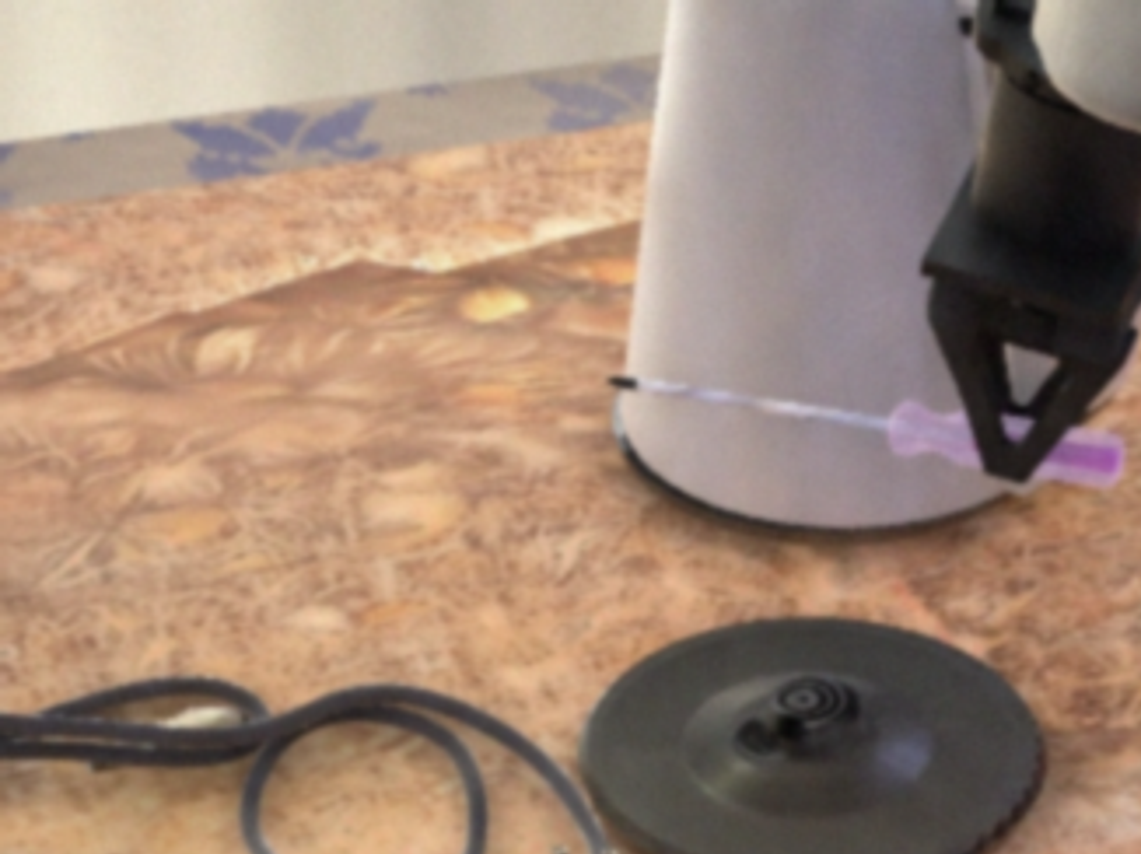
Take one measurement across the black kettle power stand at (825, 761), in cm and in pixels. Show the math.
True size ≈ 15.7 cm
Edge pixels: (578, 761), (1046, 761)
Apparent size = 1046 - 578 = 468 px
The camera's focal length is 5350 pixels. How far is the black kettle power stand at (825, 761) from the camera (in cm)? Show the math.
Distance from the camera = focal length · true size / apparent size = 5350 · 15.7 / 468 = 179.5 cm
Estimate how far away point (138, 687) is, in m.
1.835
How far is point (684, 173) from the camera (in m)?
1.887
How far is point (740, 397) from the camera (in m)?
1.809
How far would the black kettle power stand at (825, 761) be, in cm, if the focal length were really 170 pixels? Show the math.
Distance from the camera = focal length · true size / apparent size = 170 · 15.7 / 468 = 5.7 cm
